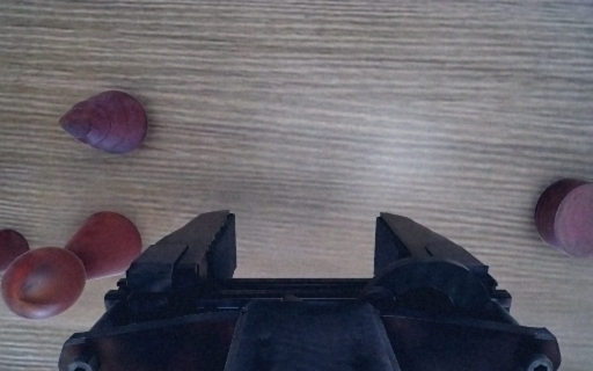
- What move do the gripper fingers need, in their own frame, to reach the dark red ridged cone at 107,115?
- 0.094 m left, 0.044 m up, 0.052 m forward
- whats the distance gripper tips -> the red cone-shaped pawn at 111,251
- 0.121 m
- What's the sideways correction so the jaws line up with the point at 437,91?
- 0.074 m right
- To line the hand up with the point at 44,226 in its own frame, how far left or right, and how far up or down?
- 0.154 m left, 0.023 m down
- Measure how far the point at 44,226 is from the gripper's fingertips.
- 0.176 m
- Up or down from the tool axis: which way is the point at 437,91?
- up
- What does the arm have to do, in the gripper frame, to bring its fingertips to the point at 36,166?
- 0.155 m left, 0.013 m up, 0.085 m forward
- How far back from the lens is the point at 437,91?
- 0.207 m
